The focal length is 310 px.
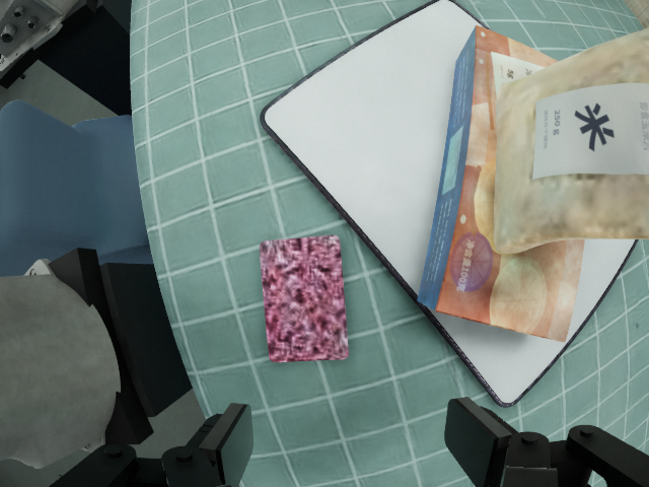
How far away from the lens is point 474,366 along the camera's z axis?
19.4 cm

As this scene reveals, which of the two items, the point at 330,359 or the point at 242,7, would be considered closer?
the point at 330,359

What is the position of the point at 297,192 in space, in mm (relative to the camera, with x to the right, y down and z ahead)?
(-19, -36, 218)

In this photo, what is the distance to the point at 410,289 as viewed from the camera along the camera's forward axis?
0.658 feet

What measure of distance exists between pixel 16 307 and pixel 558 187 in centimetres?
32.9

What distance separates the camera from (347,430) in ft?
0.665

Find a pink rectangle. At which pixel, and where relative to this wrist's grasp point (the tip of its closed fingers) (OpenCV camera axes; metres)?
(308, 321), offset (-0.021, -0.017, 0.102)

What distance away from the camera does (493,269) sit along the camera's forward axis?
0.153m

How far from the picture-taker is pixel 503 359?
0.635 ft

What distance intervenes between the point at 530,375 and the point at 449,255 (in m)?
0.139

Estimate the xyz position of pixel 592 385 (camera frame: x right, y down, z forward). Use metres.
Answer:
(0.246, 0.130, 0.191)

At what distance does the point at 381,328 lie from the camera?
0.681 feet

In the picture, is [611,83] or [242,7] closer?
[611,83]

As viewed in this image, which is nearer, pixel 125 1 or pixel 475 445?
pixel 475 445

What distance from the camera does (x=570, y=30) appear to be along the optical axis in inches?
8.54

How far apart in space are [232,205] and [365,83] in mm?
136

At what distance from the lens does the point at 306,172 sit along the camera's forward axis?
210 millimetres

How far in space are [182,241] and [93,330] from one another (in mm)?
103
